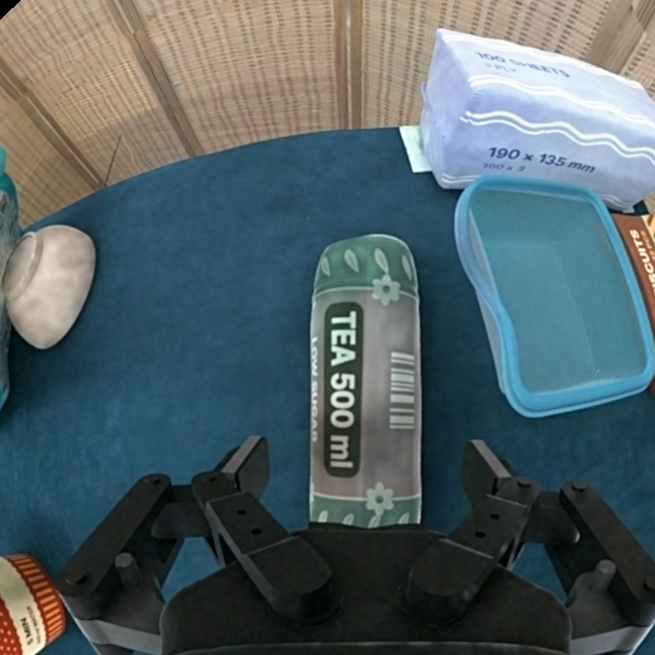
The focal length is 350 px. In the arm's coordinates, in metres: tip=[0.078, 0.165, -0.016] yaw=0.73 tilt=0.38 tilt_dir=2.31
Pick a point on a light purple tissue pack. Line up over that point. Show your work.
Light purple tissue pack: at (562, 119)
Where the gripper would land: (365, 454)
Gap right in the picture ≈ 0.121 m
Gap up in the picture ≈ 0.197 m
Picture right, in the arm's axes = (cos(yaw), sin(yaw)) = (cos(0.73), sin(0.73)) = (0.745, 0.667)
Picture up, in the arm's axes = (-sin(yaw), cos(yaw)) = (-0.667, 0.745)
Move = gap right · picture right + gap up · picture up = 0.121 · (0.745, 0.667) + 0.197 · (-0.667, 0.745) = (-0.041, 0.227) m
Goal = tip + move = (0.078, 0.165) + (-0.041, 0.227) = (0.037, 0.392) m
Distance to move = √((-0.041)² + 0.227²) = 0.231 m
Lined up already (within 0.02 m)? 0.231 ≥ 0.02, so no
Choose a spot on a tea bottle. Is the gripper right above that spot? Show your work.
Tea bottle: at (357, 370)
Where the gripper would land: (365, 454)
Gap right in the picture ≈ -0.005 m
Gap up in the picture ≈ 0.039 m
Picture right, in the arm's axes = (cos(yaw), sin(yaw)) = (cos(0.73), sin(0.73)) = (0.745, 0.667)
Picture up, in the arm's axes = (-sin(yaw), cos(yaw)) = (-0.667, 0.745)
Move = gap right · picture right + gap up · picture up = -0.005 · (0.745, 0.667) + 0.039 · (-0.667, 0.745) = (-0.030, 0.026) m
Goal = tip + move = (0.078, 0.165) + (-0.030, 0.026) = (0.048, 0.191) m
Distance to move = √((-0.030)² + 0.026²) = 0.040 m
Lined up (within 0.02 m)? 0.040 ≥ 0.02, so no
